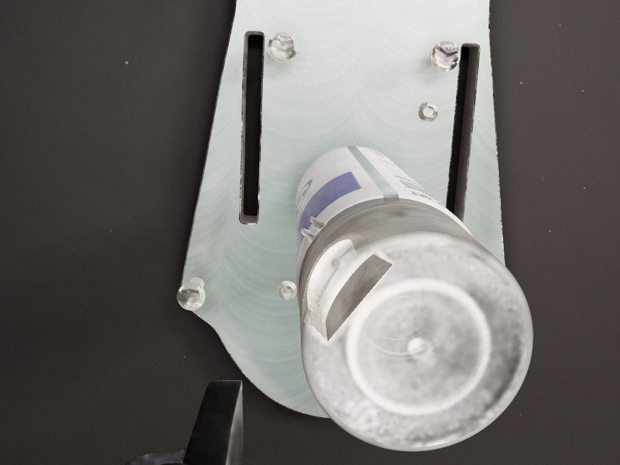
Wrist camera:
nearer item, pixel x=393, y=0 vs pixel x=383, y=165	Pixel x=383, y=165.
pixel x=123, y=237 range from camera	15.8 inches.
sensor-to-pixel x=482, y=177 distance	14.8 inches.
